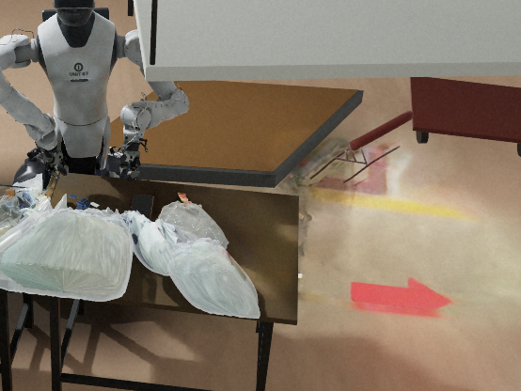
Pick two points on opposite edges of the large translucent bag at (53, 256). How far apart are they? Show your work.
Physical size ≈ 37.1 cm
Opposite edges: (49, 295), (60, 200)
Apparent size = √((60 - 49)² + (295 - 200)²) = 96 px
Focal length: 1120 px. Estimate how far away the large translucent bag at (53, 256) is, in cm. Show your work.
Depth = focal length × physical size / apparent size = 1120 × 37.1 / 96 = 432.8 cm
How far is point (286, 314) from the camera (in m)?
4.134
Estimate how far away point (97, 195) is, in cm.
461.4
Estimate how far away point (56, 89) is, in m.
4.542
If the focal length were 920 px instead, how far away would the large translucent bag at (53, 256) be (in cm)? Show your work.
Depth = focal length × physical size / apparent size = 920 × 37.1 / 96 = 355.5 cm
